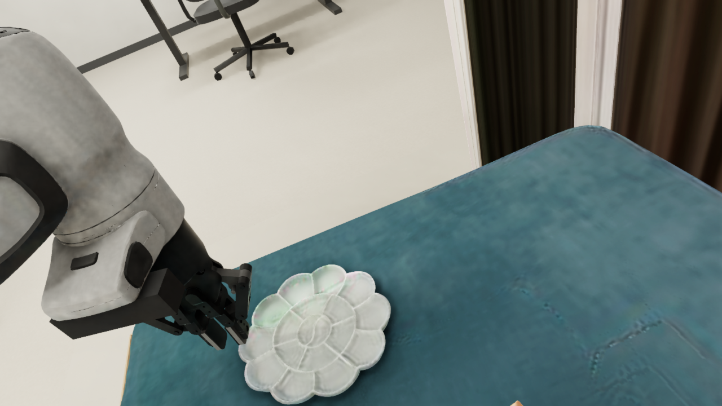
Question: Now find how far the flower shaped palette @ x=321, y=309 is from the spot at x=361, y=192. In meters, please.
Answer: 1.3

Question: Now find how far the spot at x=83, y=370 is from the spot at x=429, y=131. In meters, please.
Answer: 1.6

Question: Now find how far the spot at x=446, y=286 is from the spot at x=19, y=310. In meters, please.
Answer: 2.1

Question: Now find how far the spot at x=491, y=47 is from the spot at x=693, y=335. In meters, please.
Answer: 0.8

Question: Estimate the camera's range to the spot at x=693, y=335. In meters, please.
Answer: 0.4

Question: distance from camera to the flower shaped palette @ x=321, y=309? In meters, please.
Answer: 0.5

